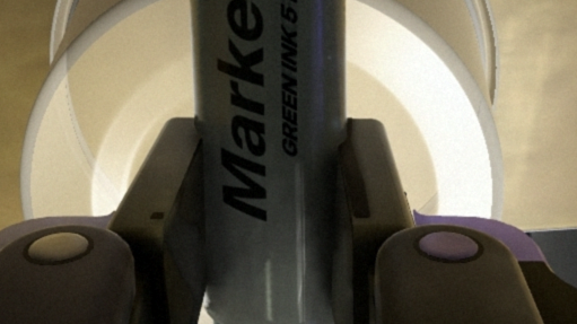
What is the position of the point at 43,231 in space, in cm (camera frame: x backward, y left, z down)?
(-6.8, 2.2, 0.6)

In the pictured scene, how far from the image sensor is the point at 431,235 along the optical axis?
65 mm

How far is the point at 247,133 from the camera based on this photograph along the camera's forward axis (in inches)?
3.61

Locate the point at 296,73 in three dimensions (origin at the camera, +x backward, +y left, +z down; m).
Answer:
(-0.088, -0.001, -0.010)

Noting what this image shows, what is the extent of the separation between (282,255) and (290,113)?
0.02 meters

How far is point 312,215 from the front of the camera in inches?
3.72

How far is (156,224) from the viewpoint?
7.4 centimetres

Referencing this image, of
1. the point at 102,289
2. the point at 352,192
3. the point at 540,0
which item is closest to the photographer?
the point at 102,289

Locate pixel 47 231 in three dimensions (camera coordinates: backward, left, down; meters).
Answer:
(-0.068, 0.021, 0.006)

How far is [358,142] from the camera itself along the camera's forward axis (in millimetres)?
95

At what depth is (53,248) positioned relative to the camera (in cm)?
6.4

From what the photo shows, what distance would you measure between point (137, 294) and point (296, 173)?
0.096 feet

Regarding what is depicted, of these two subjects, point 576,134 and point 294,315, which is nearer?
point 294,315

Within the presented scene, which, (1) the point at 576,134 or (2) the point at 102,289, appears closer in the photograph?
(2) the point at 102,289

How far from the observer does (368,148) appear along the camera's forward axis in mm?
93

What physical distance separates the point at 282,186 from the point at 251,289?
0.051ft

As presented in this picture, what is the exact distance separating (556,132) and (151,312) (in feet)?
0.53

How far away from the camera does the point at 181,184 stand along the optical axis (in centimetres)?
8.3

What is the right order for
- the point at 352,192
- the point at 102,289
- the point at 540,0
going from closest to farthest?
the point at 102,289
the point at 352,192
the point at 540,0

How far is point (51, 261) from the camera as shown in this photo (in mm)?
62

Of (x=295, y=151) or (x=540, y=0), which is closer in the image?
(x=295, y=151)

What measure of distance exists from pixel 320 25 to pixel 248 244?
2.9 cm
